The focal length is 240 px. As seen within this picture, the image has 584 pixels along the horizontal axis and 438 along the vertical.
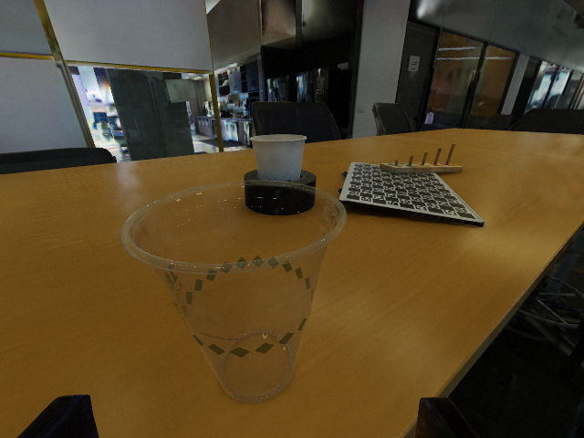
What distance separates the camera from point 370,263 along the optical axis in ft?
0.848

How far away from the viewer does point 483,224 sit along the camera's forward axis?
0.331 metres

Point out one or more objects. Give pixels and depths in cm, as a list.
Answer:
- white cup (279,158): 35.9 cm
- checkered board (390,197): 39.7 cm
- wooden number peg toy (429,169): 57.2 cm
- clear cup (227,295): 8.4 cm

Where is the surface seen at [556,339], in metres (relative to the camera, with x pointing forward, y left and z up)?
(1.312, -1.429, -0.654)

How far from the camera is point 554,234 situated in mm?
312

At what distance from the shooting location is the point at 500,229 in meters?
0.327

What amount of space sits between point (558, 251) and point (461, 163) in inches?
19.91

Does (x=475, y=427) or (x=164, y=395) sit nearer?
(x=164, y=395)

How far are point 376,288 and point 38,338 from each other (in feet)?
0.873

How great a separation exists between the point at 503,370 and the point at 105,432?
1.636 meters

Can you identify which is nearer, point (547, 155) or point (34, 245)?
point (34, 245)

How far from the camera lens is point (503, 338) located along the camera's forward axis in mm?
1320

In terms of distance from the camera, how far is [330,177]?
0.578m

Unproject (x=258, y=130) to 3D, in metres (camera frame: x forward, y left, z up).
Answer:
(1.034, 0.142, 0.379)

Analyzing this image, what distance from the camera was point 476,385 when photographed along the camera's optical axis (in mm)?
1101

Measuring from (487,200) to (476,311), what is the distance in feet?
1.061

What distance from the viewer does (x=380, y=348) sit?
0.549ft

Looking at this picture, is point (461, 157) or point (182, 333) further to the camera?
point (461, 157)
